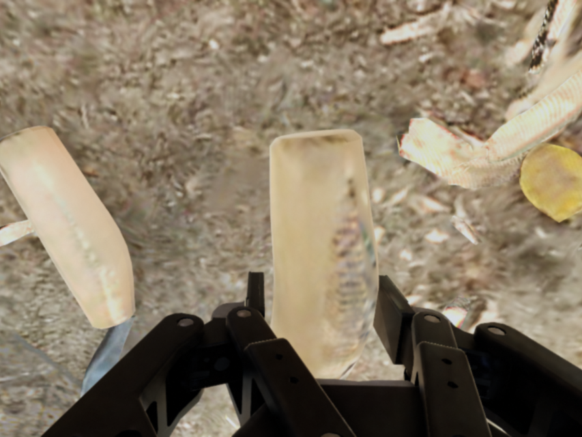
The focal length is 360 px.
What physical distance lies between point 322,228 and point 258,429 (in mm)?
71

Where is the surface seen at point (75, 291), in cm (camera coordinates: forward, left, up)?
(21.0, 13.2, -4.4)

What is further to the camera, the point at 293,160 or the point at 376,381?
the point at 293,160

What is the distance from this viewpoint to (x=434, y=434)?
0.071 meters

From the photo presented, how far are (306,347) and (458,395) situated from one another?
2.78 inches

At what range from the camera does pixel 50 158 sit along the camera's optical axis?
7.66 inches

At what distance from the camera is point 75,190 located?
202 millimetres

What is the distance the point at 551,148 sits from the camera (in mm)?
215

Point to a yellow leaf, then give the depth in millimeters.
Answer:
(557, 167), 218 millimeters

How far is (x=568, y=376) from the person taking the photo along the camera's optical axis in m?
0.098

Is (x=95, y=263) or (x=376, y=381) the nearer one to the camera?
(x=376, y=381)

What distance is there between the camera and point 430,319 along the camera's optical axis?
122 millimetres

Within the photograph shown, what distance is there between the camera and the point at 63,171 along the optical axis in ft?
0.652

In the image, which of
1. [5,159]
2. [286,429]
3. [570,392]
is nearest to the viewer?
[286,429]

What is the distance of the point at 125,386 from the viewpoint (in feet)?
0.265

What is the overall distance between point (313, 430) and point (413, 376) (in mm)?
46

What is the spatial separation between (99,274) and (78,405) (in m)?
0.150

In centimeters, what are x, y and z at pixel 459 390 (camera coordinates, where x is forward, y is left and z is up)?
(8.4, -3.8, -3.9)
